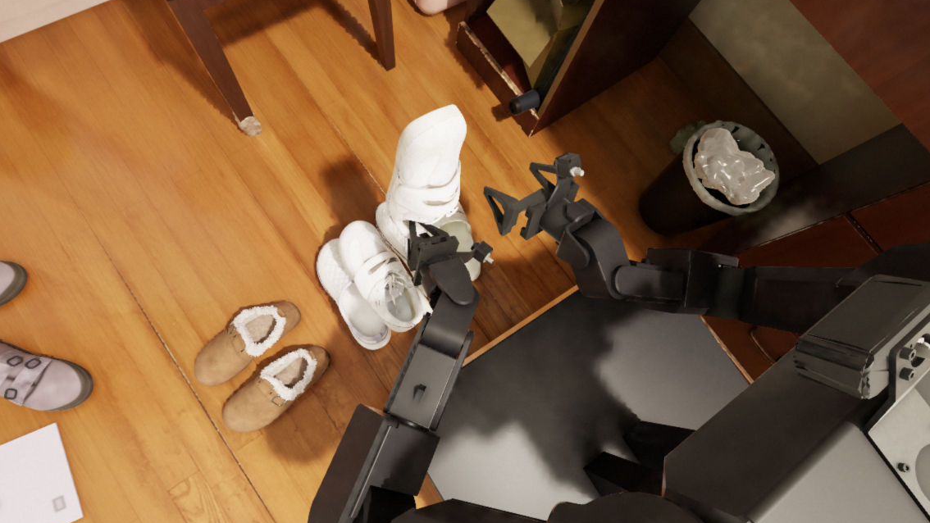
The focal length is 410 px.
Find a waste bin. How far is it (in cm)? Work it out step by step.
Pixel: (722, 178)
Endpoints: (692, 135), (718, 221)
Apparent span = sqrt((718 - 692)^2 + (221 - 135)^2) = 90 px
Physical span ≈ 20.7 cm
Distance from the camera = focal length * physical span / apparent span = 410 * 20.7 / 90 = 94.3 cm
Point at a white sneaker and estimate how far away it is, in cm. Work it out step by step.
Pixel: (412, 194)
Endpoints: (393, 167), (459, 174)
Apparent span = sqrt((459 - 393)^2 + (174 - 167)^2) = 66 px
Physical span ≈ 9.7 cm
Distance from the camera = focal length * physical span / apparent span = 410 * 9.7 / 66 = 60.3 cm
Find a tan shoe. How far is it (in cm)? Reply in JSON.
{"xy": [279, 320], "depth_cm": 85.5}
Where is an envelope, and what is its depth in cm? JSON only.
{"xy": [38, 466], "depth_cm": 81.6}
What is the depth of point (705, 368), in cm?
79.9
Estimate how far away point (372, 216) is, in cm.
103.1
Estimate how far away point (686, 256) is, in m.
0.642
